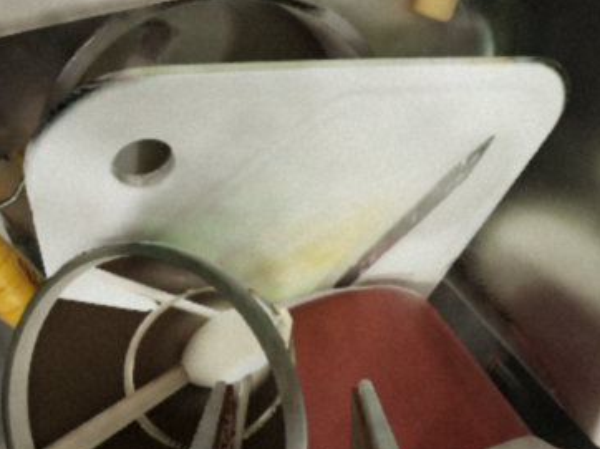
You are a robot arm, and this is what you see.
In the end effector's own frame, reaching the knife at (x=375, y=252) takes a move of five centimetres to the right, three centimetres up and eleven centimetres forward.
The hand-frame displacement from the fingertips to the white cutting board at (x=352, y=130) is two centimetres to the right, ten centimetres up and four centimetres forward.
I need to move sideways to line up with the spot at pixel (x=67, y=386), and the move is ten centimetres to the left.
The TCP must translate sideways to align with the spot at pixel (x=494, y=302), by fourteen centimetres to the right.
